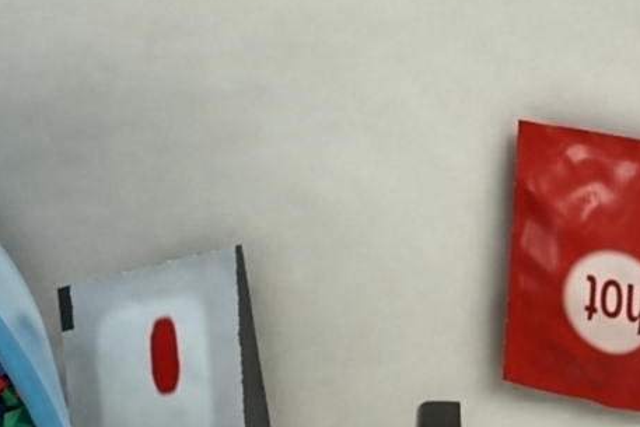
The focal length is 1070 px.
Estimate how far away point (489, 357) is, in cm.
24.2
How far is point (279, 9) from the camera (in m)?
0.218
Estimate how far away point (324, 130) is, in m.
0.226
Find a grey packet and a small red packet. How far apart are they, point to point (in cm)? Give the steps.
Grey packet: at (139, 392), depth ≈ 23.9 cm
Small red packet: at (639, 195), depth ≈ 22.1 cm
Offset across the image ≈ 11.7 cm
Depth offset = 23.9 - 22.1 = 1.8 cm
Total distance = √(offset across the image² + depth offset²) = √(11.7² + 1.8²) = 11.8 cm
